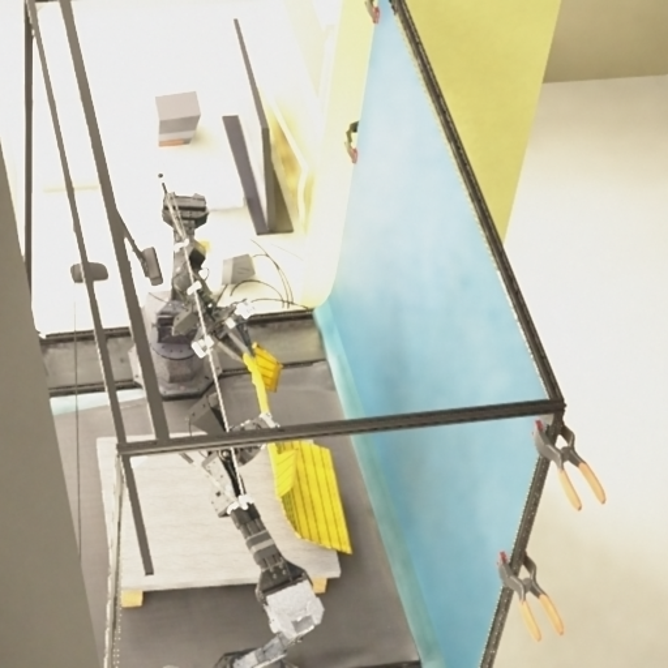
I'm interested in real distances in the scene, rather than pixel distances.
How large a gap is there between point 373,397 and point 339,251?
0.392 metres

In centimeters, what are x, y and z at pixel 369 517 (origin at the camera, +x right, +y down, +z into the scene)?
(8.0, 40.7, 461.4)

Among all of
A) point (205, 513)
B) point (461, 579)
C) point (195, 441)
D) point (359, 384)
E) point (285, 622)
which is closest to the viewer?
point (195, 441)

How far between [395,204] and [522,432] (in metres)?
0.828

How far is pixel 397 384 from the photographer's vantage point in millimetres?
4472

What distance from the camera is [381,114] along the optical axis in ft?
14.419

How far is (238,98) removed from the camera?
5.441 meters

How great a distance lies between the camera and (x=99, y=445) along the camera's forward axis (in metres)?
4.543

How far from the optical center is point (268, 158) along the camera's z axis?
16.547 ft

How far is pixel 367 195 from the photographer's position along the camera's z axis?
14.996ft

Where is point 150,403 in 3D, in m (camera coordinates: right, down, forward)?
(-0.302, 0.115, 3.420)

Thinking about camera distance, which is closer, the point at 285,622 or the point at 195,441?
the point at 195,441

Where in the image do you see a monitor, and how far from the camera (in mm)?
(253, 170), 5330 mm

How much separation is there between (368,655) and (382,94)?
1.179 metres

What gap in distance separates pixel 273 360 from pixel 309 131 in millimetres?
1018

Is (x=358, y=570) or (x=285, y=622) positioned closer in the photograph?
(x=285, y=622)

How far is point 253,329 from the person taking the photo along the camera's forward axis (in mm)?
4976

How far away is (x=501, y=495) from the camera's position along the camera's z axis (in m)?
3.836
